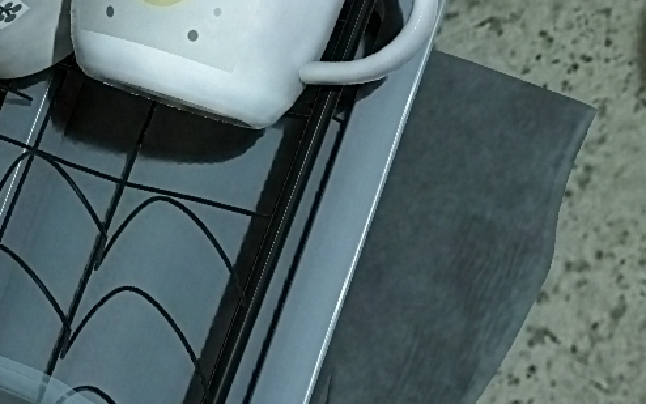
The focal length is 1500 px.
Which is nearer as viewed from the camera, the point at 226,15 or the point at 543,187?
the point at 226,15

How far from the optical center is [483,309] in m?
0.597

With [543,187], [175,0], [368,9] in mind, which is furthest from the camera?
[543,187]

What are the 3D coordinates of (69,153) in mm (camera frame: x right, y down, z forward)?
(-113, -22, 663)

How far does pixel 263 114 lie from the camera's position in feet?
1.767

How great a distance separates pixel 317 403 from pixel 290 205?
0.104 meters

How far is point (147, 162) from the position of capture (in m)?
0.643

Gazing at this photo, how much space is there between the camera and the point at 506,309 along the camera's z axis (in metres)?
0.593

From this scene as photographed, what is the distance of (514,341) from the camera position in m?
0.590

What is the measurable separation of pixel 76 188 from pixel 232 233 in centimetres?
7.9

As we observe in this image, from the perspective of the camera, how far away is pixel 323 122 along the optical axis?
552mm

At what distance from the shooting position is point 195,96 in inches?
20.48

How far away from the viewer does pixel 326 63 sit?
1.763 feet

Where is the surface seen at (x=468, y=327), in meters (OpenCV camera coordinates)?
(0.057, 0.050, 0.598)

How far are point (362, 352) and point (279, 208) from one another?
9.3cm

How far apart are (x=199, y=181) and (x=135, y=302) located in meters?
0.058

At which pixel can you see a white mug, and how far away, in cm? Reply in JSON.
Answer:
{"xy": [195, 7], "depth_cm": 50.7}

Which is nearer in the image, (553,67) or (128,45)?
(128,45)
